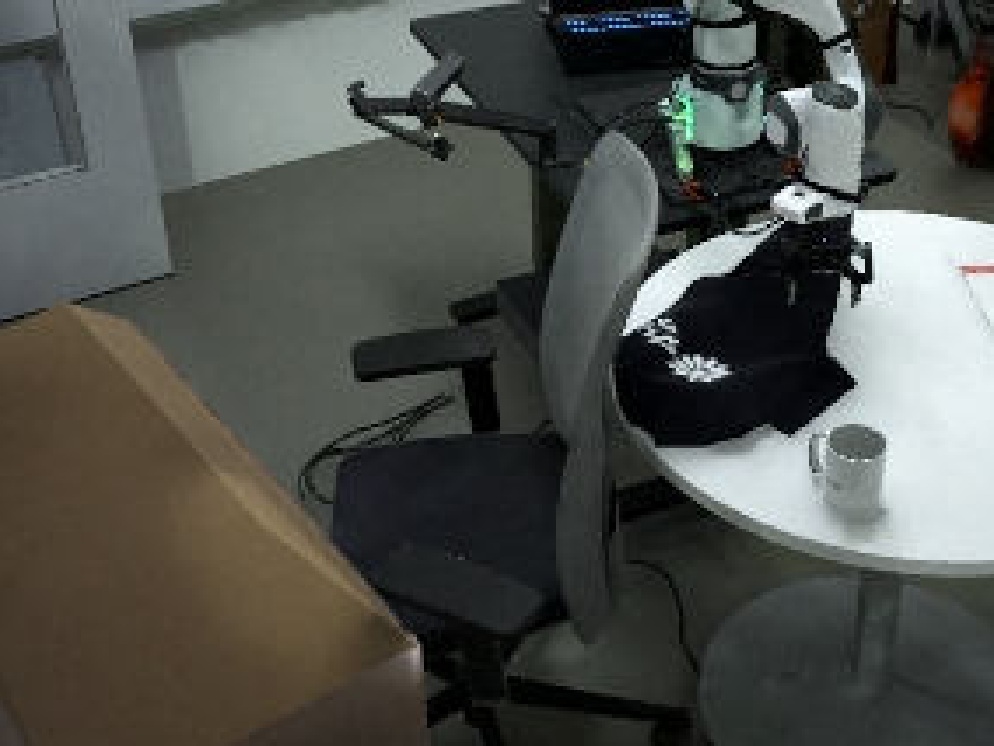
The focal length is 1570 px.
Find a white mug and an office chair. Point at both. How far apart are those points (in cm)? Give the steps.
White mug: pixel (855, 460), depth ≈ 202.8 cm
Office chair: pixel (460, 565), depth ≈ 213.8 cm
Offset in the image plane ≈ 54.9 cm
Depth offset = 213.8 − 202.8 = 11.0 cm
Total distance = √(offset in the image plane² + depth offset²) = √(54.9² + 11.0²) = 56.0 cm
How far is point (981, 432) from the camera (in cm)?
224.2
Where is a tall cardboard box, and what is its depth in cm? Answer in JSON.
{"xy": [155, 646], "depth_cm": 109.9}
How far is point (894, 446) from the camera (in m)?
2.211
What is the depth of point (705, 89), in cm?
280.8
